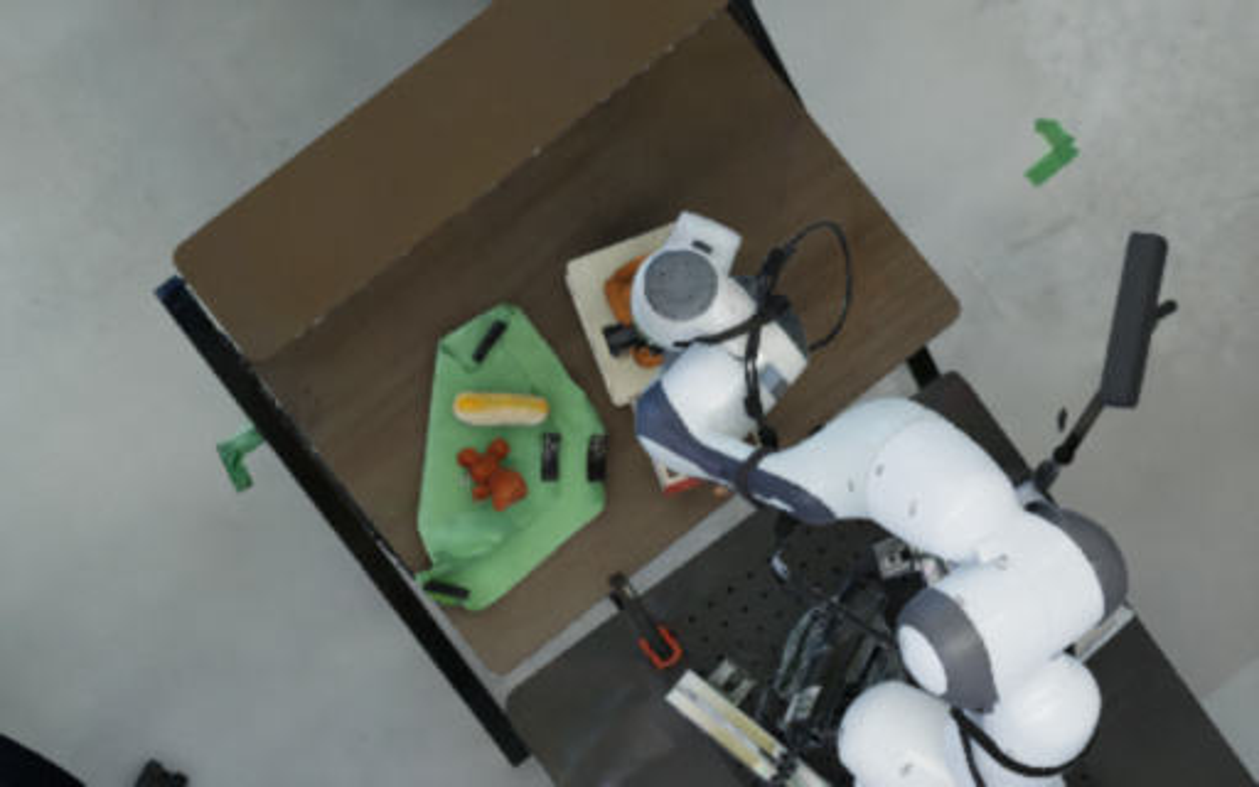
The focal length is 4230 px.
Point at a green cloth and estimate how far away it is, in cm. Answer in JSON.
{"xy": [564, 448], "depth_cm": 443.1}
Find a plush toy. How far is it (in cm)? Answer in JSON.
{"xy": [502, 485], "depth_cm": 437.7}
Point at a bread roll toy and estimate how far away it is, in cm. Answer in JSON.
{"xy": [497, 409], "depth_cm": 440.5}
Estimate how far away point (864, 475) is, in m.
3.74
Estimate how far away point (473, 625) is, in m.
4.41
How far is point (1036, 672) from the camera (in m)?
3.71
